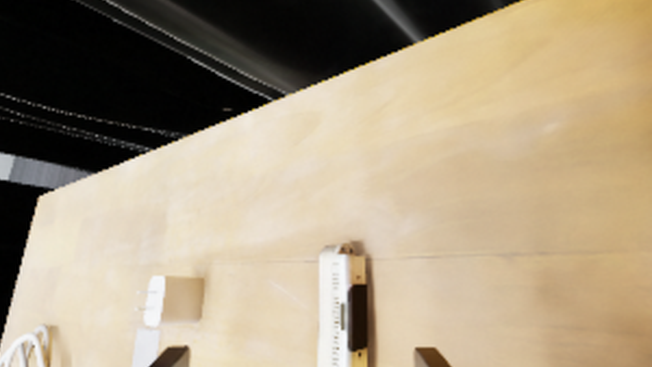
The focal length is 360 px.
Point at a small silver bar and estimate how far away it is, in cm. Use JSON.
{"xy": [346, 298], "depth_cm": 22.1}
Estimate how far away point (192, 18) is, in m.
0.259
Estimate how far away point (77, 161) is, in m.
0.777
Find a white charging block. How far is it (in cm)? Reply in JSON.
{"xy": [183, 292], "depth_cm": 32.8}
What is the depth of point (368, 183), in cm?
26.0
